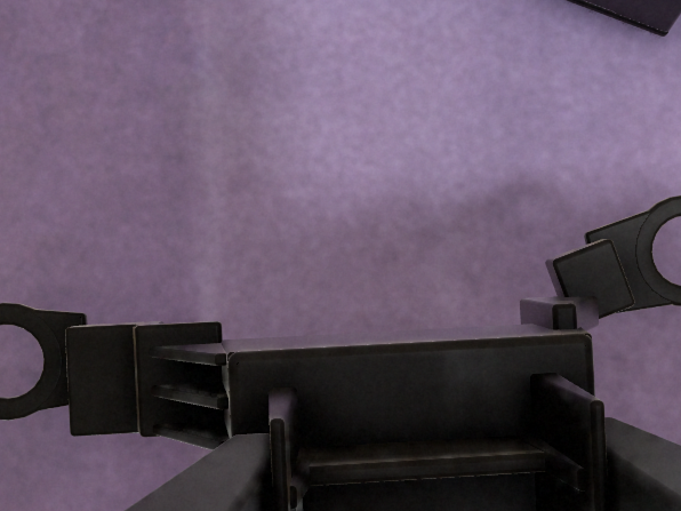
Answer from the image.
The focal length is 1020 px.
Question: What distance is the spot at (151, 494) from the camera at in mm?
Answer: 86 millimetres

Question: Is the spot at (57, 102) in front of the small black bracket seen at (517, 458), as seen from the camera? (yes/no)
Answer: no

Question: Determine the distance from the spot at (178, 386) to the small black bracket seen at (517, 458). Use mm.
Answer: 46 millimetres

